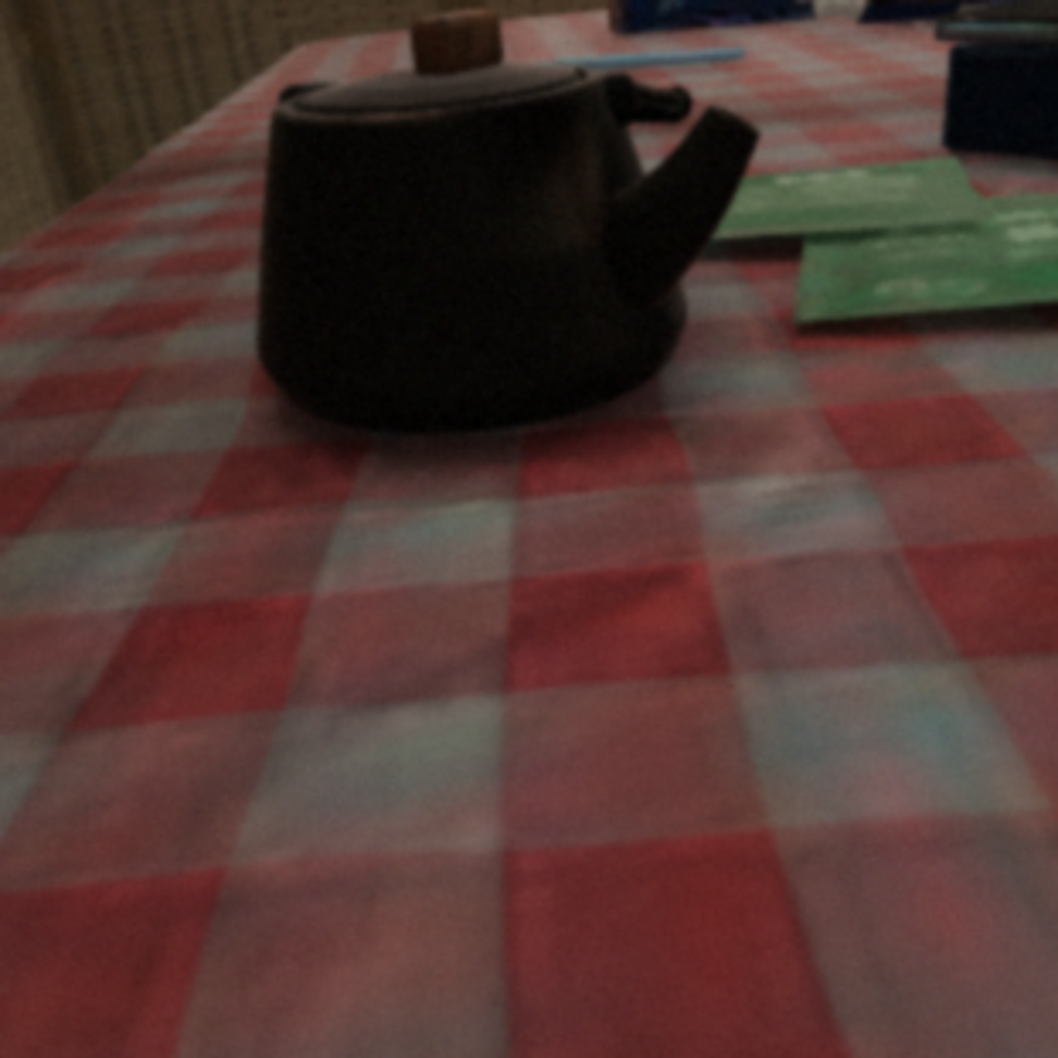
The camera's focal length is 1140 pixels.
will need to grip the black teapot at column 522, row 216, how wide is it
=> approximately 61 mm
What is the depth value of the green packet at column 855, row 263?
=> approximately 294 mm
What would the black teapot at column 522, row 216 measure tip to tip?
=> approximately 88 mm
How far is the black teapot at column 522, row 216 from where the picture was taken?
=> approximately 211 mm
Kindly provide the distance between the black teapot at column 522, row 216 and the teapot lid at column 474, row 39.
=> approximately 48 mm
